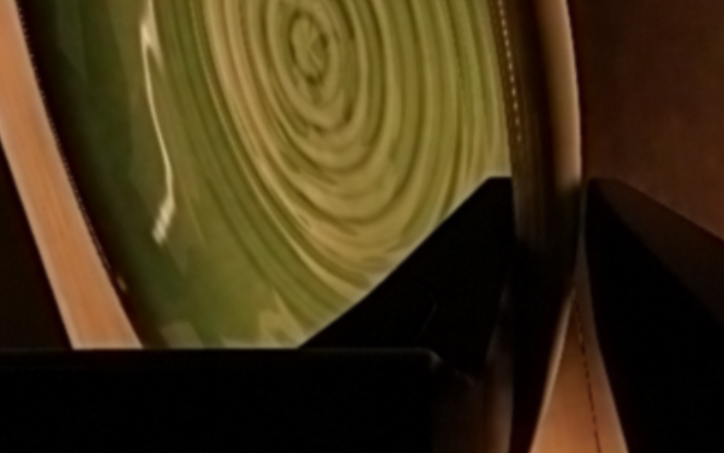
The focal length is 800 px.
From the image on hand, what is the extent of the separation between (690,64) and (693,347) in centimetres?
10.6

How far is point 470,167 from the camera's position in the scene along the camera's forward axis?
0.452ft

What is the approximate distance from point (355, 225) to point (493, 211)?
0.297ft

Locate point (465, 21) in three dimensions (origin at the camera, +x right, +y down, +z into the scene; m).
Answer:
(0.017, -0.033, 0.126)

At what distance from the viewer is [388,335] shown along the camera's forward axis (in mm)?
64

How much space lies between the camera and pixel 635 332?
83 millimetres

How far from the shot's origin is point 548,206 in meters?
0.081

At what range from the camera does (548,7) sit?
0.257 ft

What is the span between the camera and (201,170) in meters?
0.231

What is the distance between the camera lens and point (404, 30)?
0.468 feet

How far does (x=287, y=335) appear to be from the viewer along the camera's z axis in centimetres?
21.1

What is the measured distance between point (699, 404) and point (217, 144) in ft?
0.579

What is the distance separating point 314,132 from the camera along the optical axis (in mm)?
183

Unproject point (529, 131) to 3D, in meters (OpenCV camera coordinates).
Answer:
(0.017, -0.010, 0.078)

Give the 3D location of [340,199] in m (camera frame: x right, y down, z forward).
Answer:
(-0.004, -0.006, 0.183)
